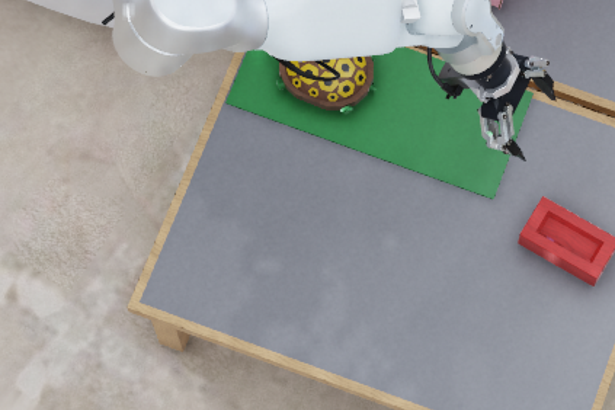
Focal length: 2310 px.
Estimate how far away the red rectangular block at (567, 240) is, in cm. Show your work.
Physical span: about 11.7 cm
Edge pixels: (529, 219), (607, 263)
Apparent span = sqrt((607 - 529)^2 + (263 - 219)^2) = 90 px
Distance = focal length * physical span / apparent span = 2310 * 11.7 / 90 = 300.3 cm
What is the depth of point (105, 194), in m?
3.284
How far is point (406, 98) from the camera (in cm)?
309.1
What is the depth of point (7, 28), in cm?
335.5
